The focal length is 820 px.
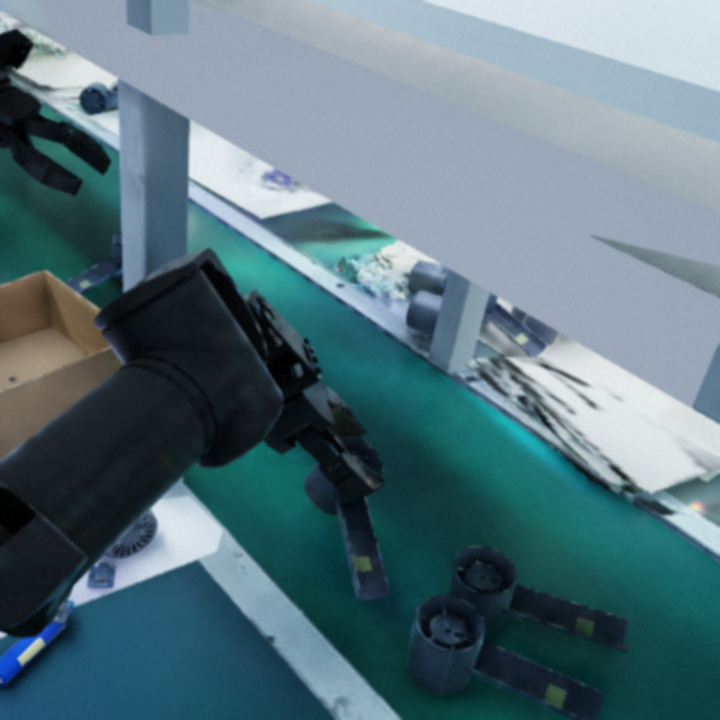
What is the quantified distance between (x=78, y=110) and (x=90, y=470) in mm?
1689

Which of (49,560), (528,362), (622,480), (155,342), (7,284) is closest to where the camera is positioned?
(49,560)

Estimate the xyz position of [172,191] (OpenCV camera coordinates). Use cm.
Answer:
(-16.0, -14.3, 69.6)

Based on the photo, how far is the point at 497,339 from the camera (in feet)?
4.060

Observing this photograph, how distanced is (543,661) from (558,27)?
64.0 cm

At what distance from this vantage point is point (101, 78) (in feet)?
6.912

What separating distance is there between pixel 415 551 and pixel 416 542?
0.58 inches

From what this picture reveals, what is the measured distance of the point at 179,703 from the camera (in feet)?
2.214

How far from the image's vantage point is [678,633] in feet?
2.652

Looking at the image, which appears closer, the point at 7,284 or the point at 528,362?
the point at 7,284

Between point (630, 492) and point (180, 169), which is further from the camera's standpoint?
point (630, 492)

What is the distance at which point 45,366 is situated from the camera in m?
1.037

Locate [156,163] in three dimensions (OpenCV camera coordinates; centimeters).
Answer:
(-16.7, -16.1, 67.3)

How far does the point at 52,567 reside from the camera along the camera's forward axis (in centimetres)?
34.8

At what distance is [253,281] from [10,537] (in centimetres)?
98.3

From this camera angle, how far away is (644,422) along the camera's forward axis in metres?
1.066

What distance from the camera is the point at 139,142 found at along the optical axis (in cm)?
66.2

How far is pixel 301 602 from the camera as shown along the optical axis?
785 mm

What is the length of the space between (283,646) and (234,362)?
13.00 inches

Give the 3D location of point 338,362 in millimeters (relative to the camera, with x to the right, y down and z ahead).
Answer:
(-31, 3, 1148)

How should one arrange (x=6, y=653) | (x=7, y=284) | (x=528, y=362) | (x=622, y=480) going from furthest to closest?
(x=528, y=362)
(x=7, y=284)
(x=622, y=480)
(x=6, y=653)

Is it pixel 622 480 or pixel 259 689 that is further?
pixel 622 480

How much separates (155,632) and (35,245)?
0.816 meters
